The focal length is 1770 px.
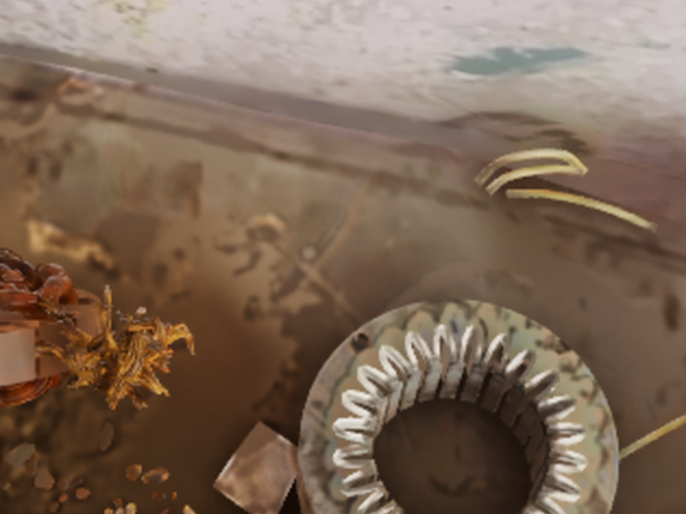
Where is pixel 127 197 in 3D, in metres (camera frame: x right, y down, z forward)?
(-0.071, -0.020, 0.579)

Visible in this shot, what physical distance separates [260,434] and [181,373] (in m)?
0.03

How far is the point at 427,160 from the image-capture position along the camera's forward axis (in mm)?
590

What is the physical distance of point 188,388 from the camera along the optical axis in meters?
0.55

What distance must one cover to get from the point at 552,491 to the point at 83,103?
8.08 inches

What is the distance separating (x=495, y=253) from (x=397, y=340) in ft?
0.20

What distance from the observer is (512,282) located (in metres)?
0.57

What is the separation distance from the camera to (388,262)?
574mm

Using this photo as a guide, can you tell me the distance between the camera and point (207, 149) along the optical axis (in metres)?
0.59

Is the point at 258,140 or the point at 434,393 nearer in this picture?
the point at 434,393

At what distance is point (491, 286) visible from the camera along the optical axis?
1.877 feet

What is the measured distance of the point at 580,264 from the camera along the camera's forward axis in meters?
0.58

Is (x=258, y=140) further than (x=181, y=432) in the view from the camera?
Yes

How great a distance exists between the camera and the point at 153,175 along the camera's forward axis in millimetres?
582

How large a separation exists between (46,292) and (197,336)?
0.09m

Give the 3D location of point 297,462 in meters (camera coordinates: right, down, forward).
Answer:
(-0.014, 0.063, 0.542)
